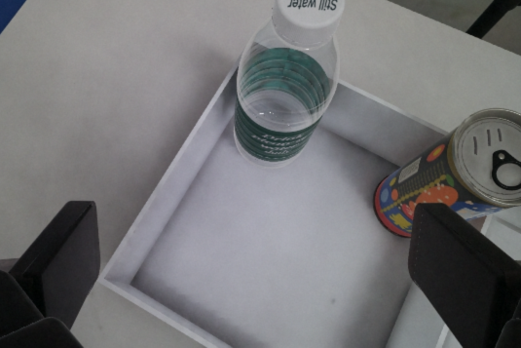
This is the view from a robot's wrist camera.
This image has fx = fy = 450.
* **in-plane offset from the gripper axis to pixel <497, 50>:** Right by 0.24 metres, then up by 0.03 metres.
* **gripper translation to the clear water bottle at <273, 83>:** Right by 0.02 metres, then up by 0.02 metres, then forward by 0.11 metres.
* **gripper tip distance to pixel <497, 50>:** 0.39 metres.
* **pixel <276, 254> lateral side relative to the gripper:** Right.
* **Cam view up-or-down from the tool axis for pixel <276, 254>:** Down.
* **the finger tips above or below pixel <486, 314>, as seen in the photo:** Above.
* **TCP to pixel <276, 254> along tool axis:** 0.19 metres.
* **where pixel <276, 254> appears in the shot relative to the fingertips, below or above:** Below.
